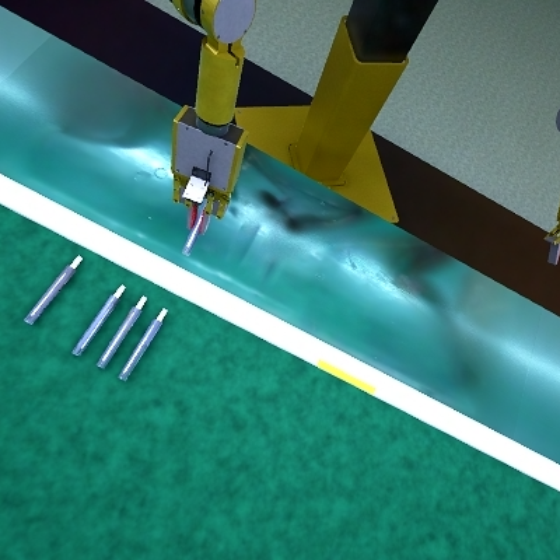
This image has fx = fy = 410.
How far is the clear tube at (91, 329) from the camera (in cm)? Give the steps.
Actual size ≈ 13.2 cm
Edges: (75, 353), (123, 285)
Size in pixels = √((123 − 75)² + (353 − 285)²) = 83 px
Depth = focal length × actual size ÷ size in pixels = 410 × 13.2 ÷ 83 = 65.2 cm
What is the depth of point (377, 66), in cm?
93.9
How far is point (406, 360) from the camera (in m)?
0.809
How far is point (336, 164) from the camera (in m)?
1.322
